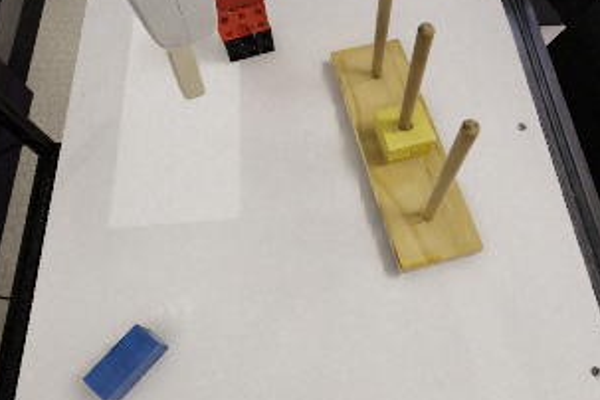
The blue block at [103, 381] has a width of 3.6 centimeters.
Looking through the camera, the blue block at [103, 381] is about 39.0 centimeters away.
